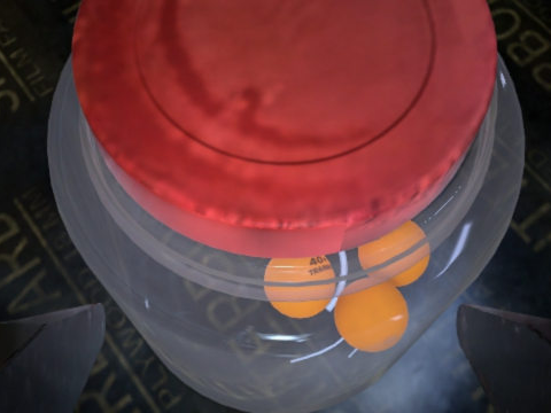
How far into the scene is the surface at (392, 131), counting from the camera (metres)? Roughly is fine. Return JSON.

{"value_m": 0.19}

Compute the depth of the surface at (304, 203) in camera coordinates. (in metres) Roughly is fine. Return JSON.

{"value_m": 0.18}

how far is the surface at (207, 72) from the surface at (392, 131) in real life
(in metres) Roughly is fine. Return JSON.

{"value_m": 0.06}

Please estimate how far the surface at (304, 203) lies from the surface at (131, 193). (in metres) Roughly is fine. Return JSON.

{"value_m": 0.05}

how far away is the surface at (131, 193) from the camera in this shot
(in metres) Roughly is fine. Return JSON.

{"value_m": 0.20}

